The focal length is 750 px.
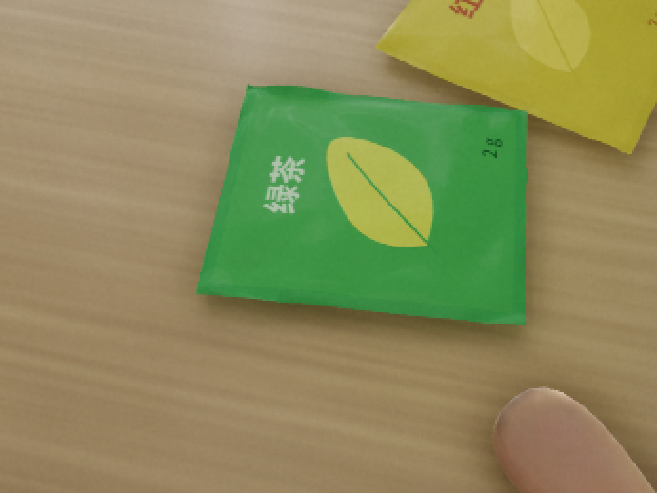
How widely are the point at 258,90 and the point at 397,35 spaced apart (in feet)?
0.14

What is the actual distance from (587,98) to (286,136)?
8.2 centimetres

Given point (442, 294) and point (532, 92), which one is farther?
point (532, 92)

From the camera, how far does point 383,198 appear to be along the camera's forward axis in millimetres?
185

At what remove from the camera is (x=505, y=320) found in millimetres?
168

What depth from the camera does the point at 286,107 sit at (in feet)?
0.66

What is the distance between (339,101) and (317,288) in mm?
57

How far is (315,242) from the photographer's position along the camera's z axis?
17.9 cm

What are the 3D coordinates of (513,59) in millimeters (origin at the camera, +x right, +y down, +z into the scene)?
(51, -52, 207)

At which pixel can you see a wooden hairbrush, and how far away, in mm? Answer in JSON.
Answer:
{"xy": [553, 429], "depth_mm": 147}

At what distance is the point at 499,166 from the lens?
0.623 feet

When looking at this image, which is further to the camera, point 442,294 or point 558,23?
point 558,23

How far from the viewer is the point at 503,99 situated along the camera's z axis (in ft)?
0.66

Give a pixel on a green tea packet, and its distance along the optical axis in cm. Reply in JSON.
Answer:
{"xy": [454, 250], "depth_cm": 17.7}

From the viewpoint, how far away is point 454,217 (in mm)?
181

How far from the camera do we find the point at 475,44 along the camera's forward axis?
211mm

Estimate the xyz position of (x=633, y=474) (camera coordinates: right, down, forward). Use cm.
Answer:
(5.9, 4.4, 14.1)

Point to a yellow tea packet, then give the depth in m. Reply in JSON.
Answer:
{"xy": [528, 44], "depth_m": 0.210}

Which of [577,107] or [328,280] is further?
[577,107]

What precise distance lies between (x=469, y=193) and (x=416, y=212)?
0.049 ft
